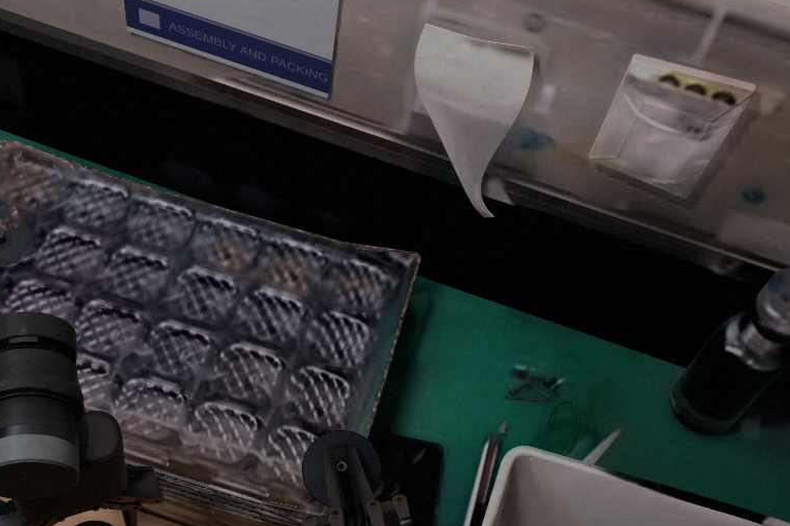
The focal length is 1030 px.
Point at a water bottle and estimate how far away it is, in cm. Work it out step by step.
Pixel: (727, 387)
Edge pixels: (697, 353), (756, 398)
Span in the image = √((756 - 697)² + (398 - 353)²) = 74 px
Physical span ≈ 7.2 cm
Depth = focal length × physical span / span in the image = 1030 × 7.2 / 74 = 100.2 cm
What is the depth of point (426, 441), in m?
1.072
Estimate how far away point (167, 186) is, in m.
1.216
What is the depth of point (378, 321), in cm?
105.9
